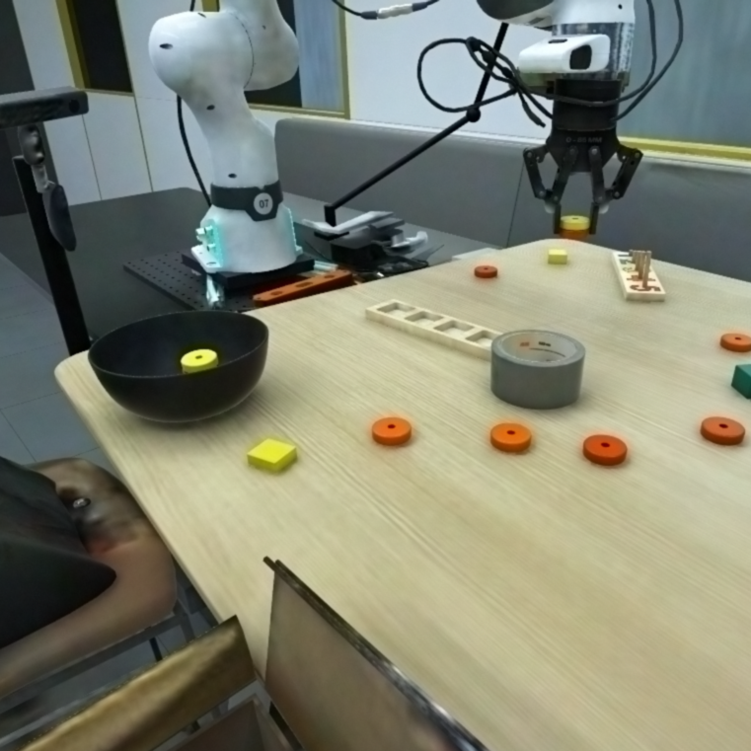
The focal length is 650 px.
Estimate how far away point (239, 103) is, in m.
0.995
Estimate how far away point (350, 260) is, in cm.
130.0
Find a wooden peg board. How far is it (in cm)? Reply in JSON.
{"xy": [641, 282], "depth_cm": 96.4}
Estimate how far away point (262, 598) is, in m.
0.429
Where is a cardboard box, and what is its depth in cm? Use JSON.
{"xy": [323, 700], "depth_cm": 32.8}
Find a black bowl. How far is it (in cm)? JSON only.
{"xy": [149, 393], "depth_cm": 58.4}
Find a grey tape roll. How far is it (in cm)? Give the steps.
Position in the image: (550, 364)
Endpoints: (490, 369), (582, 369)
Size in pixels = 582 - 490 = 92 px
Actual size: about 9.2 cm
Depth = focal length * actual size / size in pixels = 650 * 9.2 / 92 = 65.0 cm
